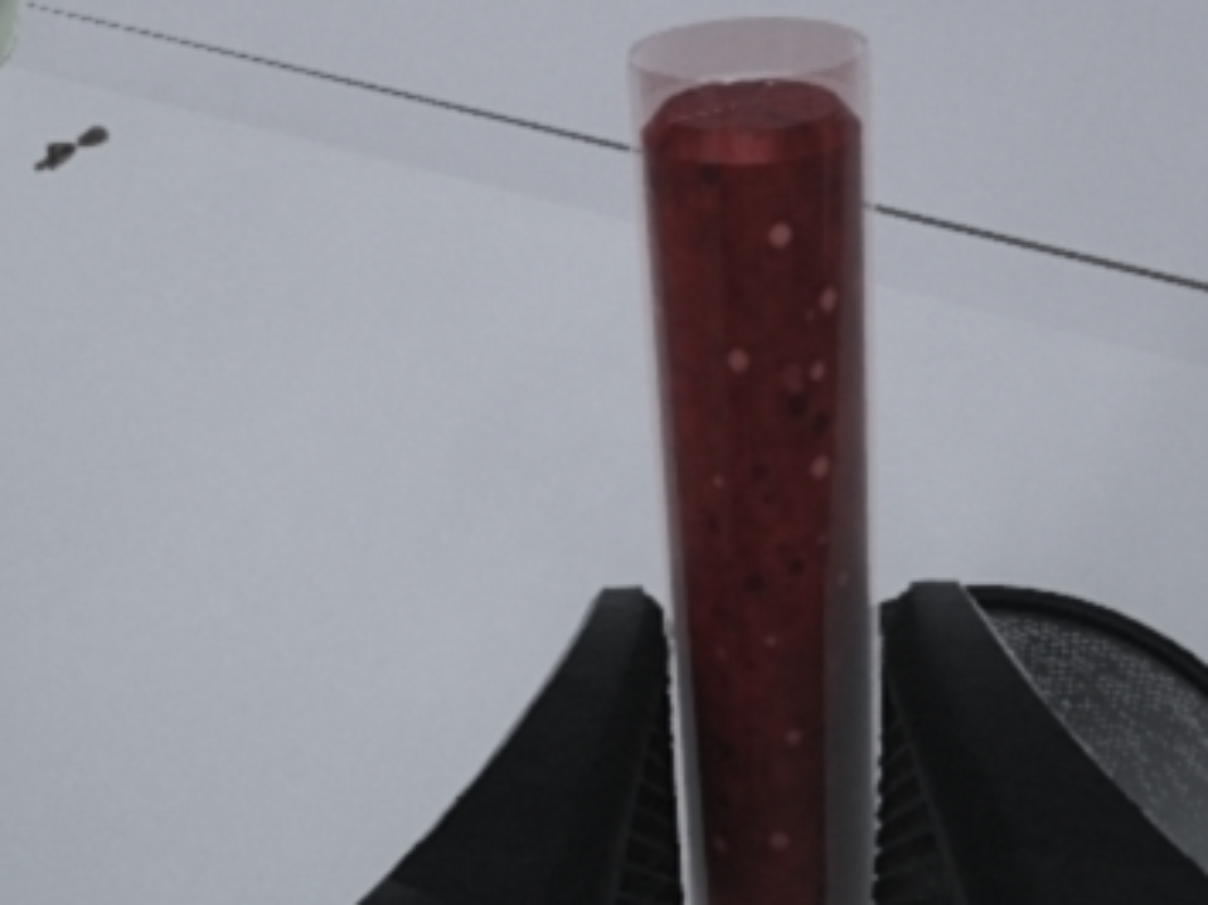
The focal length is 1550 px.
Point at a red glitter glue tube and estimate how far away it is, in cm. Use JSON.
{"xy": [757, 658], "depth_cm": 9.8}
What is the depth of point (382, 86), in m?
0.50
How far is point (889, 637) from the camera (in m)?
0.10
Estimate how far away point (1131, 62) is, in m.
0.47
